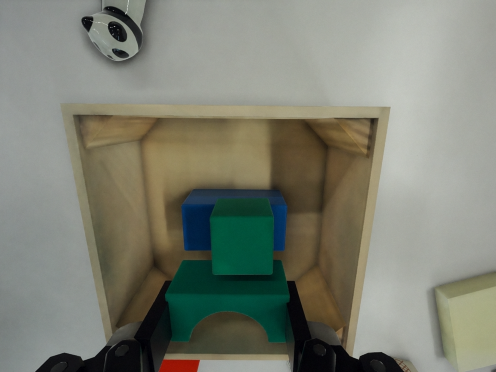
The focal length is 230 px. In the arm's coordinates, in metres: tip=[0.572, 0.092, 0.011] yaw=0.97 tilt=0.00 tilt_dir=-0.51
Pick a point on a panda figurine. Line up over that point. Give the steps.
Panda figurine: pixel (115, 17)
Going straight down, the gripper lands at: (234, 253)
Gap right in the picture ≈ -0.061 m
Gap up in the picture ≈ 0.147 m
Picture right, in the arm's axes = (cos(yaw), sin(yaw)) = (cos(0.97), sin(0.97)) = (0.565, 0.825)
Picture up, in the arm's axes = (-sin(yaw), cos(yaw)) = (-0.825, 0.565)
Move = gap right × picture right + gap up × picture up = -0.061 × (0.565, 0.825) + 0.147 × (-0.825, 0.565) = (-0.156, 0.033) m
New position = tip + move = (0.572, 0.092) + (-0.156, 0.033) = (0.416, 0.125) m
Distance to move = √((-0.156)² + 0.033²) = 0.159 m
Already lined up (within 0.02 m)? 0.159 ≥ 0.02, so no
